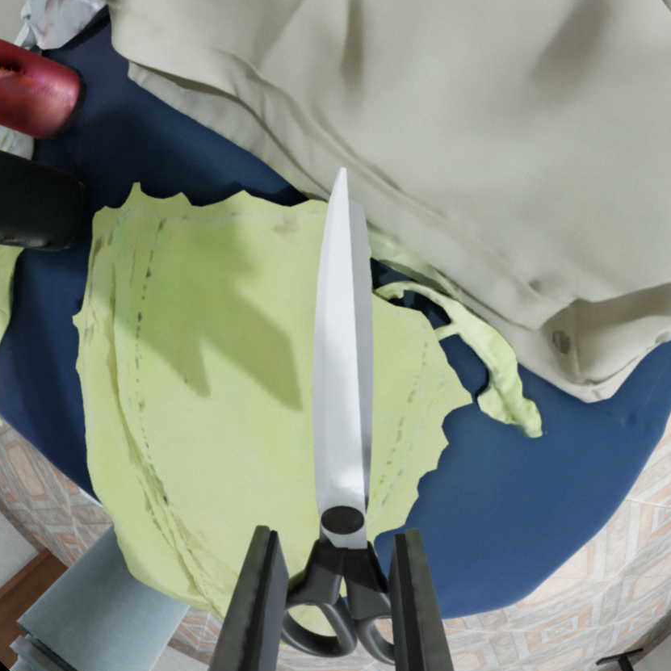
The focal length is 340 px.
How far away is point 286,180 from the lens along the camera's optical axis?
0.149m

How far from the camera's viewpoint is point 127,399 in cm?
16.5

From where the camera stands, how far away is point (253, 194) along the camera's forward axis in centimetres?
15.3

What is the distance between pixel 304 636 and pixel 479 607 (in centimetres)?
17.1

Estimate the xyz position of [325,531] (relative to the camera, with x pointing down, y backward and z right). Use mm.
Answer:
(56, -86, -3)

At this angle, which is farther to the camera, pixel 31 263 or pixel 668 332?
pixel 31 263

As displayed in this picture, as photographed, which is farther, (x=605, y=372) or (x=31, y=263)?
(x=31, y=263)

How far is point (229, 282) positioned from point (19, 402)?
0.270 meters

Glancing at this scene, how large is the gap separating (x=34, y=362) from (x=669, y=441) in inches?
68.04

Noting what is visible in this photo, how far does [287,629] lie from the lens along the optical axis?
0.095 m

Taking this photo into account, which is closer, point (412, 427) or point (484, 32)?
point (484, 32)

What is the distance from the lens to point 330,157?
0.387 ft

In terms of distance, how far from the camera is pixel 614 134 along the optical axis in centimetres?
5.7

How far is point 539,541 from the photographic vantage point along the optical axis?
167 millimetres

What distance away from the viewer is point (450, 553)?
0.176m

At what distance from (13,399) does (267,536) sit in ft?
1.036

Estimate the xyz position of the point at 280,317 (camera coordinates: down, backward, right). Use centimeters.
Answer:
(-0.7, -14.3, -2.3)
